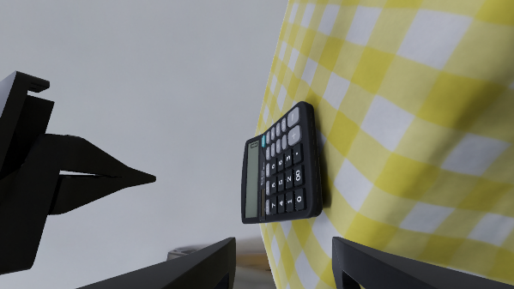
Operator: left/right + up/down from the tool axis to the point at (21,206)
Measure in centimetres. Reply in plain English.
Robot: I'd say 13.3 centimetres left and 1.3 centimetres up.
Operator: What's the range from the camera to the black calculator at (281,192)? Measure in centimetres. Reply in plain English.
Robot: Roughly 24.2 centimetres.
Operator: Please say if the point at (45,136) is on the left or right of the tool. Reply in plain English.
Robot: Looks like left.
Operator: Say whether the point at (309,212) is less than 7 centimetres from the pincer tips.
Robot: No
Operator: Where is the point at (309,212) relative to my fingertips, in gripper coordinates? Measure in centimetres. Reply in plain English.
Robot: Measured from the fingertips in the gripper's frame, the point at (309,212) lies 2.5 centimetres right, 2.4 centimetres down and 9.4 centimetres forward.
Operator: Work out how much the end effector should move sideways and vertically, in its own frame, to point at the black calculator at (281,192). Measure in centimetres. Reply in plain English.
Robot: It's 0.4 centimetres right and 2.3 centimetres down in the gripper's frame.
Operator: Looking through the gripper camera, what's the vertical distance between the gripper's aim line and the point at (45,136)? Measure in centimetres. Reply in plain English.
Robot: That's 4.7 centimetres up, gripper frame.
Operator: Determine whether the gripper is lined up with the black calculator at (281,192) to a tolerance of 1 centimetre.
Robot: No
